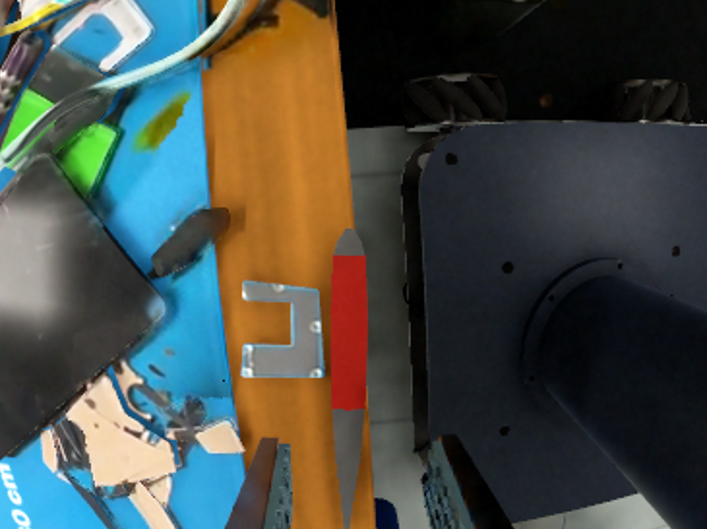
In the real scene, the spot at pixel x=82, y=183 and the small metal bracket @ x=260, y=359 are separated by 8.0 cm, point to point.
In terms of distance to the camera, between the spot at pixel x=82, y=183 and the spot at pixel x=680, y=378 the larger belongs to the spot at pixel x=680, y=378.
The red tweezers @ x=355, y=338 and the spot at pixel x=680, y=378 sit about 26.5 cm from each other.
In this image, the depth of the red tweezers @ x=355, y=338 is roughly 15.1 cm.
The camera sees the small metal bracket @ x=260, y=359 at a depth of 15.5 cm.
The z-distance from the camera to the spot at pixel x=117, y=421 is 15.2 cm.
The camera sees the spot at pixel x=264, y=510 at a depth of 9.4 cm.
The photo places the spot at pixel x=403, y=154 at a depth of 72.6 cm.
